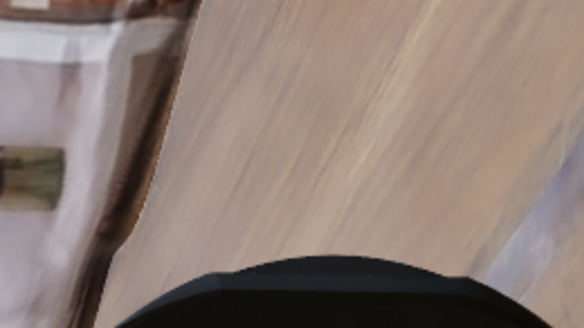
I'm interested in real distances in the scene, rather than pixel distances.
The point at (x=7, y=178) and the point at (x=396, y=326) are 59.9 cm apart.
The point at (x=162, y=84) and the point at (x=356, y=308) are 57.4 cm apart.
The point at (x=376, y=106) and the point at (x=488, y=25) are 7.6 cm apart.
From the look of it, the point at (x=376, y=106) is 53.2 cm from the camera.
Of the point at (x=396, y=326) and the point at (x=488, y=25), the camera is farther from the point at (x=488, y=25).
